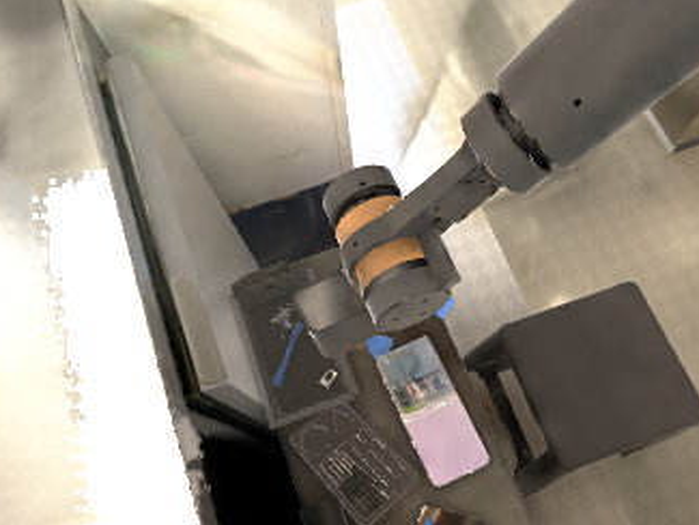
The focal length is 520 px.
Q: Give the depth of the dark brown stool at (x=579, y=364) relative to the camera. Roughly is fine. Write numbers in words.
A: eighty-eight centimetres
Q: Which is more close to camera, the surface at (x=562, y=97) or the shallow rectangular tray at (x=265, y=366)?
A: the surface at (x=562, y=97)
Q: How far is the compartment tray at (x=312, y=450) from where the picture was taken? Roughly is fine. Write numbers in words.
A: fifty-nine centimetres
Q: Report the depth value at the surface at (x=545, y=422). Roughly is fine. Write numbers in words.
A: eighty-four centimetres
